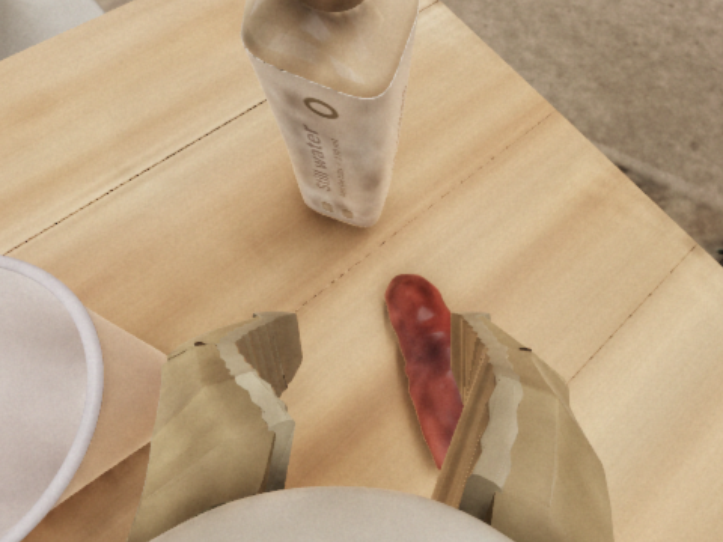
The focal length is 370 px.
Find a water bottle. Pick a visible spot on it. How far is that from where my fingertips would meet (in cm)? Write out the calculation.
Where the fingertips would meet: at (380, 336), depth: about 15.3 cm
Water bottle: at (366, 11), depth: about 11.4 cm
Ahead = object depth - fingertip depth = 11.4 - 15.3 = -3.9 cm
Right of the fingertips: about -0.2 cm
Down from the fingertips: about -10.7 cm
Total distance = sqrt(ahead^2 + right^2 + down^2) = sqrt((-3.9)^2 + (-0.2)^2 + (-10.7)^2) = 11.4 cm
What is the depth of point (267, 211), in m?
0.269
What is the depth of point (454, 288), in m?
0.266
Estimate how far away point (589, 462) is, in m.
0.062
